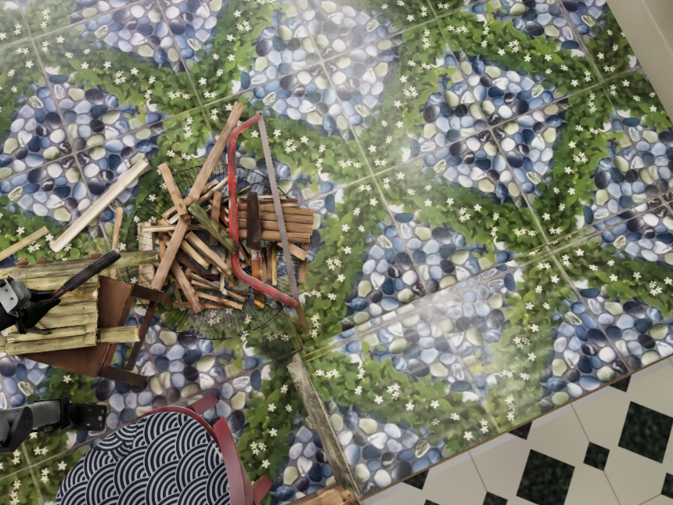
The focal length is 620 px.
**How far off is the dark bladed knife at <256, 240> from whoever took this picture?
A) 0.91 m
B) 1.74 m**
B)

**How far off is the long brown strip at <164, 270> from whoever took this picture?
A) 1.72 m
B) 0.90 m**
A)

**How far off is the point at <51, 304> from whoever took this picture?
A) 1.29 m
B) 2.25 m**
A)

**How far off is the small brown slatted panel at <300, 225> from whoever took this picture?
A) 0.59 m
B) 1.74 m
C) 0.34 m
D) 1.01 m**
B)

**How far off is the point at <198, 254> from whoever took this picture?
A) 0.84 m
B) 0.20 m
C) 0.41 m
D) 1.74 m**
D)

